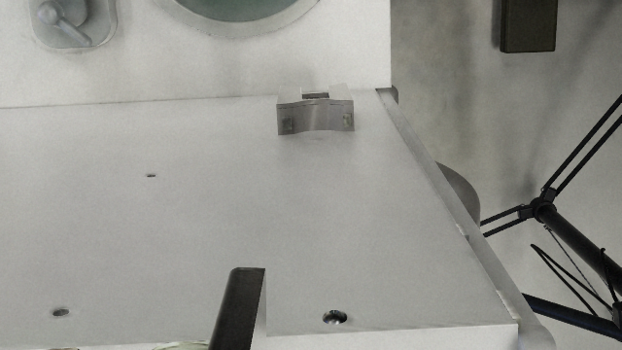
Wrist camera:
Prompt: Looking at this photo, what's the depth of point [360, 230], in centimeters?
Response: 28.0 cm

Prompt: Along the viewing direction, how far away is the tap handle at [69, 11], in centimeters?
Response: 50.5 cm

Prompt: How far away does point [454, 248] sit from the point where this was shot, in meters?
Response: 0.259 m

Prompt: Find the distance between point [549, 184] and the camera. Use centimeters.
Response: 99.6 cm

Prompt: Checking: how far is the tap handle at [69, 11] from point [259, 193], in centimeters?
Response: 25.4 cm

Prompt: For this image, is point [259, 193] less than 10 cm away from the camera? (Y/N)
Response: N

